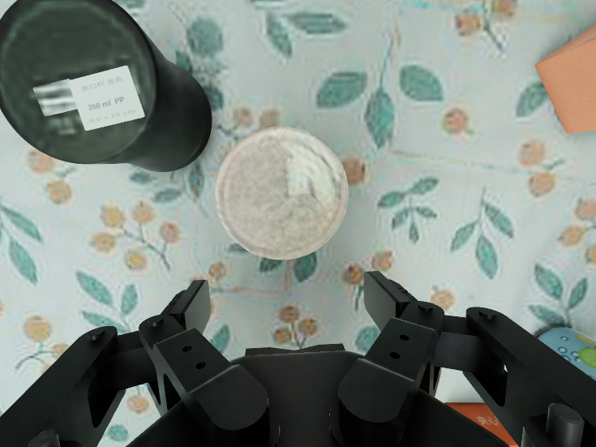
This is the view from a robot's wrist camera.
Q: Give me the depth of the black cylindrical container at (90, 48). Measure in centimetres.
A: 11.2 centimetres.
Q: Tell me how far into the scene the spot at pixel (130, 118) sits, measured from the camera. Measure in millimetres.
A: 119 millimetres.
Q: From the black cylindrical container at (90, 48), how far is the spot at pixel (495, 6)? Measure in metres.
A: 0.293 metres.
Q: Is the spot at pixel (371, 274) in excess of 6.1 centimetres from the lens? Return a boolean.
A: True
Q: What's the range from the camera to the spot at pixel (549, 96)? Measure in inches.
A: 9.3 inches.
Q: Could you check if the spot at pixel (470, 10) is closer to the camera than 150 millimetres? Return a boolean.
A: False
